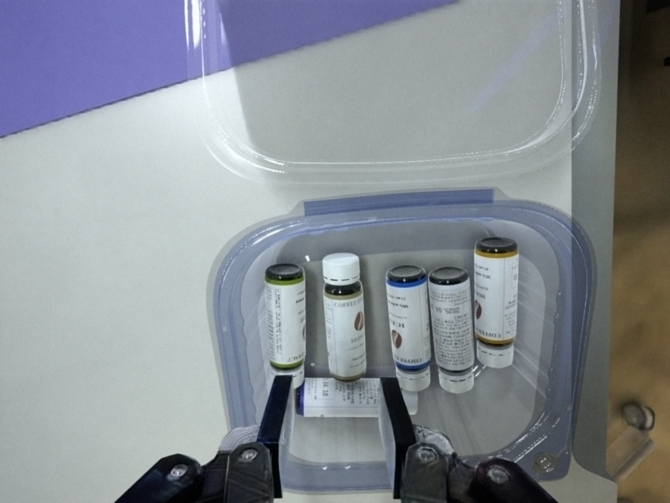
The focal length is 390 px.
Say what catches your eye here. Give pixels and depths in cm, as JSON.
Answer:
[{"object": "amber banded bottle", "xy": [498, 339], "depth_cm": 22.9}, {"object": "blue banded bottle", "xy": [415, 377], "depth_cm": 23.8}, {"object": "white bottle", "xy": [346, 321], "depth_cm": 22.5}]

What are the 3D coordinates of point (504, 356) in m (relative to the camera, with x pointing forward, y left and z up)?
(0.234, -0.102, -0.063)

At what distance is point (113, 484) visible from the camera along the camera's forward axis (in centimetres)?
29.5

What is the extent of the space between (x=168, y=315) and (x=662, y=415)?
1486mm

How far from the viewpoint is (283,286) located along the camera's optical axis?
217mm

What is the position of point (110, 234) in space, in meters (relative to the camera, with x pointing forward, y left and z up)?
(0.235, 0.135, 0.010)

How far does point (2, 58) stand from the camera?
204 millimetres

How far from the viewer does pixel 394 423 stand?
0.13 m

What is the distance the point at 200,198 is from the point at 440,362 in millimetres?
176

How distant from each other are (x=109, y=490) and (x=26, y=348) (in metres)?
0.13

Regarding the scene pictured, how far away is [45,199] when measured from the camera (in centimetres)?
22.8

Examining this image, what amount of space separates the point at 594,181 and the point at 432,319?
0.421 ft

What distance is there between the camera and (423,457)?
0.11 metres

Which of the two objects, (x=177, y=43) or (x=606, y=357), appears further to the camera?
(x=606, y=357)

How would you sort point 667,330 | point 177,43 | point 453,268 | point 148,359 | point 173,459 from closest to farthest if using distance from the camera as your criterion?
1. point 173,459
2. point 177,43
3. point 453,268
4. point 148,359
5. point 667,330

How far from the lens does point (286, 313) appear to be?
0.22m

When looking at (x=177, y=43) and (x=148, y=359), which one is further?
(x=148, y=359)

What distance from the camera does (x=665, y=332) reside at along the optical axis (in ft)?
3.53
